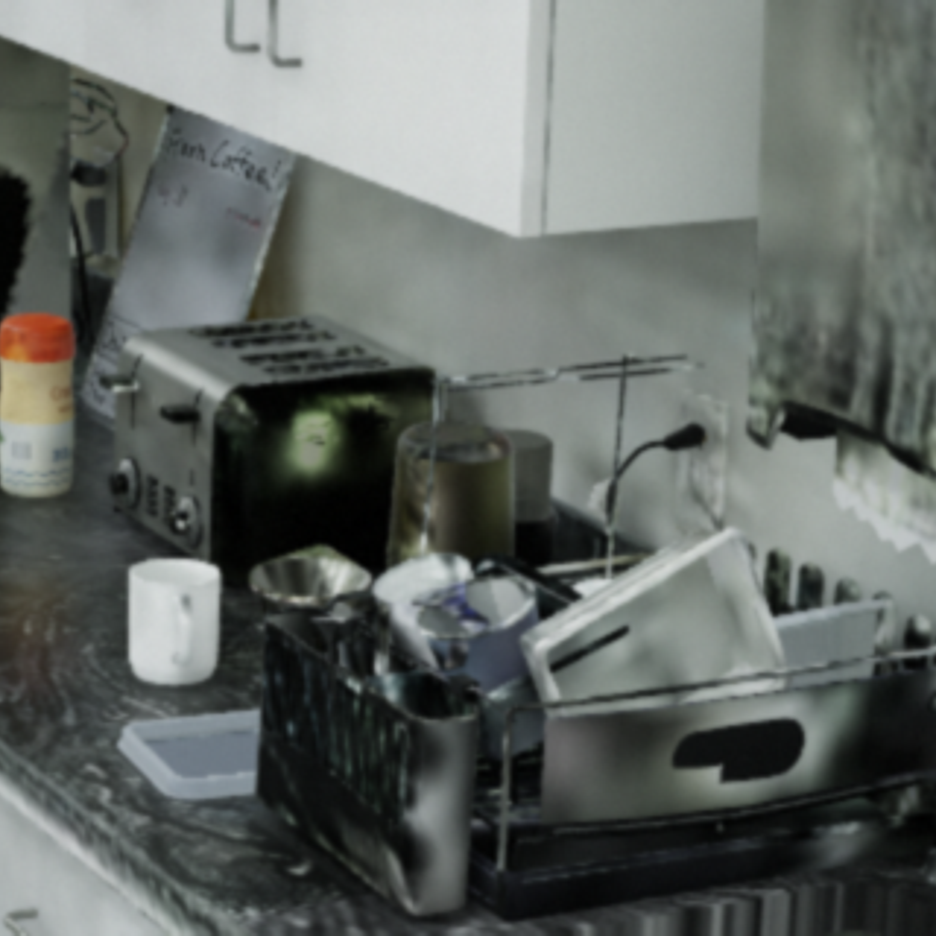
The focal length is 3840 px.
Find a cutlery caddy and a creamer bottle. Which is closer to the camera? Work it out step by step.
Cutlery caddy: at (378, 767), depth ≈ 276.4 cm
Creamer bottle: at (51, 416), depth ≈ 377.6 cm
Compare the depths: 276.4 < 377.6
Answer: cutlery caddy
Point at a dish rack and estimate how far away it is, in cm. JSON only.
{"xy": [721, 791], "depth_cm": 281.3}
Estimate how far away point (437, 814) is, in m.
2.723
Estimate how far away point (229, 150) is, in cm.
396.7
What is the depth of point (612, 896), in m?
2.788
